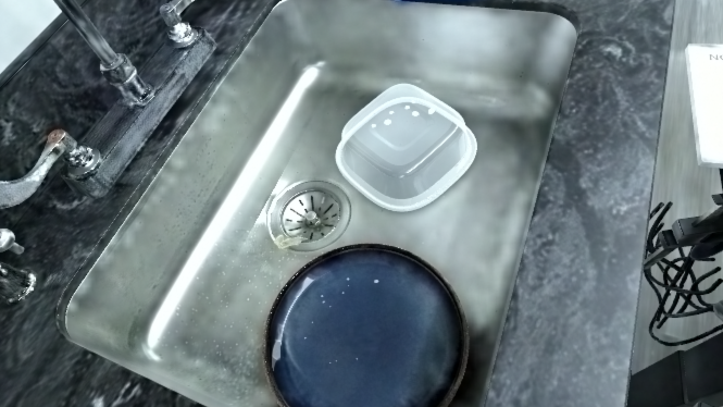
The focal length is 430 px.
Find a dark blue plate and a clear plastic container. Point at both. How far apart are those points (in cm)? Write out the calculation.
Dark blue plate: at (357, 356), depth ≈ 46.3 cm
Clear plastic container: at (432, 144), depth ≈ 53.3 cm
Gap across the image ≈ 26.5 cm
Depth gap = 53.3 − 46.3 = 7.0 cm
Total distance = √(gap across the image² + depth gap²) = √(26.5² + 7.0²) = 27.4 cm
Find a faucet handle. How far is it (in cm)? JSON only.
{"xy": [16, 192], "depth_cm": 39.3}
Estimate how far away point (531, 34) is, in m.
0.53
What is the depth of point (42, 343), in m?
0.39
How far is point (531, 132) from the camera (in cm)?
57.9
